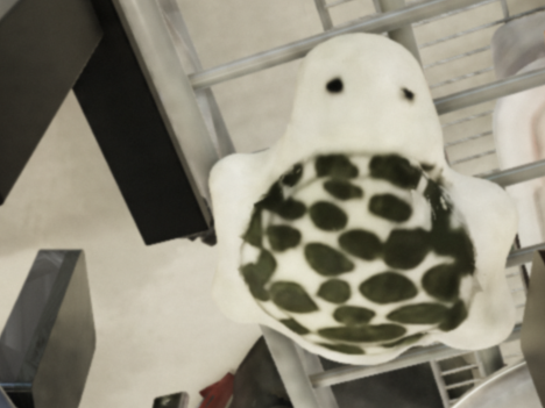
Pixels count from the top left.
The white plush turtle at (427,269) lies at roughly sixteen centimetres from the camera.
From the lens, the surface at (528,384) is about twenty-one centimetres away.
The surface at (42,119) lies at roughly sixty-two centimetres from the camera.
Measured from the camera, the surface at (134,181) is eighty-nine centimetres away.
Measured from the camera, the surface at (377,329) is seventeen centimetres away.
